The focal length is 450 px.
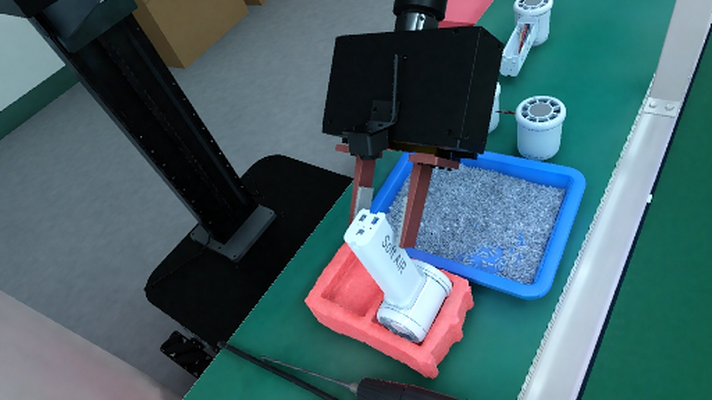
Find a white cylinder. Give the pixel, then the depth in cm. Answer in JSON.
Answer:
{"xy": [538, 118], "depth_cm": 53.3}

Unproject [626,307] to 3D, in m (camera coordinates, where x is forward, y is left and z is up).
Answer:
(0.433, -0.259, -0.103)

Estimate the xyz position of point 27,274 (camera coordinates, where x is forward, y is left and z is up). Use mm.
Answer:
(1821, 1324, -299)

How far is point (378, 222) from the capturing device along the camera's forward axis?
362 millimetres

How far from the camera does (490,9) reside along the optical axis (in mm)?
829

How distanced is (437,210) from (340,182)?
0.719 meters

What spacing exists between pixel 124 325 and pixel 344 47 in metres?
1.479

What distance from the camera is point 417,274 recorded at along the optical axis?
1.368 feet

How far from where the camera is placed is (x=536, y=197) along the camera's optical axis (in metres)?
0.530

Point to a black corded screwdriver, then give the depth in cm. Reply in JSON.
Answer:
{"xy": [398, 392], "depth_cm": 40.1}

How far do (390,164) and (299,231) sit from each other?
1.923 feet

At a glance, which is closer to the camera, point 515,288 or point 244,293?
point 515,288

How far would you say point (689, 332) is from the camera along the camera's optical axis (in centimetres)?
40.5

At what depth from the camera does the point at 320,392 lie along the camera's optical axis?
44.6cm

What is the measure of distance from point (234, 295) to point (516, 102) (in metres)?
0.781

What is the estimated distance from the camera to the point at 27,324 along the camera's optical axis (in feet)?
2.511

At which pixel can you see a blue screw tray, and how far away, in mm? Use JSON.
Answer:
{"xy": [531, 167], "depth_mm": 532}

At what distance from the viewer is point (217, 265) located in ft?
3.827

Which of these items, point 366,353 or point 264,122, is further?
point 264,122

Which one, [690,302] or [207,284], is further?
[207,284]
